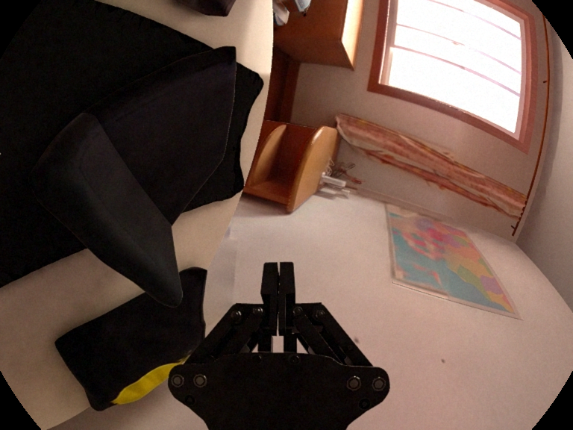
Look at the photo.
pixel (x=253, y=378) depth estimate: 7 cm
lens-to-folded black shirt at pixel (x=168, y=136) distance: 19 cm
pixel (x=180, y=169) distance from viewpoint: 22 cm
lens-to-pixel (x=139, y=339) distance: 20 cm
